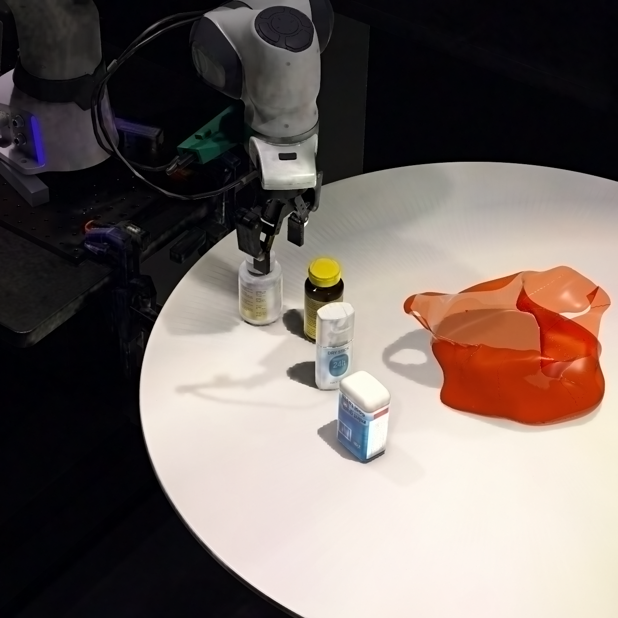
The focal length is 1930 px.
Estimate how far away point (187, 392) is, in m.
2.395
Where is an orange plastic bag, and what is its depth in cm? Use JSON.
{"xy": [530, 344], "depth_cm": 246.7}
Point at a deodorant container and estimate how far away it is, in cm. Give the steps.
Pixel: (333, 363)
Edges: (315, 364), (352, 364)
Span in the image = 352 - 315 = 37 px
Physical span ≈ 4.8 cm
Distance = focal length · physical span / span in the image = 1930 · 4.8 / 37 = 250.4 cm
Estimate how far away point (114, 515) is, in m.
3.475
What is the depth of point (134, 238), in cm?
256.6
